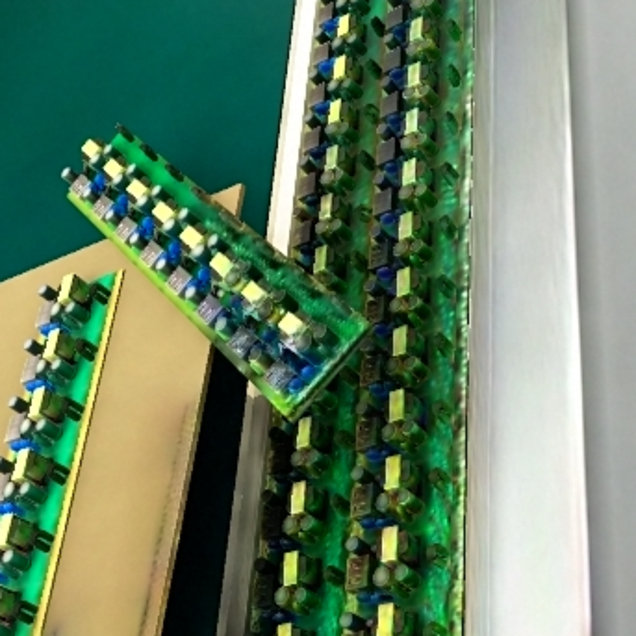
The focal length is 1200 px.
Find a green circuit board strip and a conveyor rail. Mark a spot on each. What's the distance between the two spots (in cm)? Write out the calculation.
Green circuit board strip: pixel (240, 293), depth ≈ 48.4 cm
Conveyor rail: pixel (559, 483), depth ≈ 42.9 cm
Difference across the image ≈ 13.8 cm
Depth difference = 48.4 - 42.9 = 5.5 cm
Distance = √(difference across the image² + depth difference²) = √(13.8² + 5.5²) = 14.9 cm
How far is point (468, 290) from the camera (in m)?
0.504
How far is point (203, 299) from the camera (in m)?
0.497
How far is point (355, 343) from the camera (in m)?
0.439
